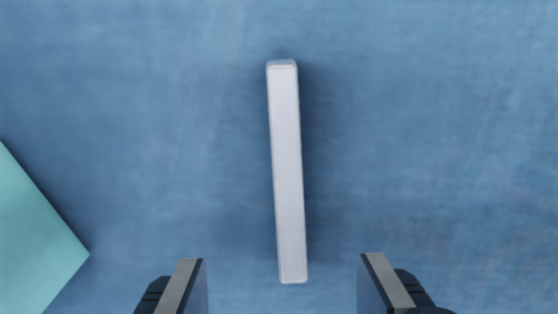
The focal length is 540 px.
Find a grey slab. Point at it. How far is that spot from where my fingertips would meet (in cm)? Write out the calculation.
Where the fingertips would meet: pixel (282, 294), depth ~ 15.0 cm
Grey slab: pixel (285, 192), depth ~ 21.9 cm
Ahead = object depth - fingertip depth = 21.9 - 15.0 = 6.9 cm
Right of the fingertips ~ 0.2 cm
Down from the fingertips ~ -2.4 cm
Total distance = sqrt(ahead**2 + right**2 + down**2) = sqrt(6.9**2 + 0.2**2 + (-2.4)**2) = 7.3 cm
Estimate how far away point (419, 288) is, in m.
0.135
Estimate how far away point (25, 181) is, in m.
0.240
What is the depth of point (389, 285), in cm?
12.8
